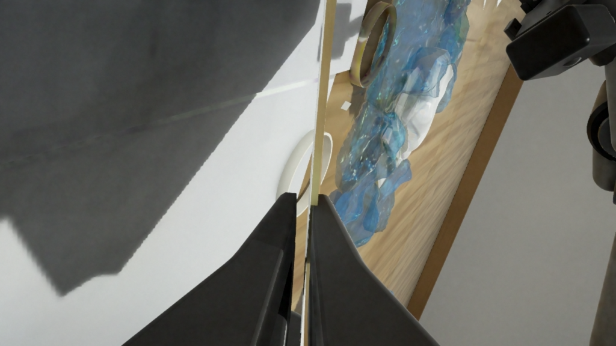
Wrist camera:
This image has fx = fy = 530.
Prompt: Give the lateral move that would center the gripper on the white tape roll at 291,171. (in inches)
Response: 0.9 left

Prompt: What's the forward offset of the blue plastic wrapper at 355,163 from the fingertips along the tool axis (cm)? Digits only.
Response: 35.8

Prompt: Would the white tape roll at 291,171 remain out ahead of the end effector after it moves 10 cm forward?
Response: yes

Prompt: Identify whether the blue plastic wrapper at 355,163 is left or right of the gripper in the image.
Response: right

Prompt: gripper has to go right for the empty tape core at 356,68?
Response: yes

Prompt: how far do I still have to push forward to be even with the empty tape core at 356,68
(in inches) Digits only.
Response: 13.4

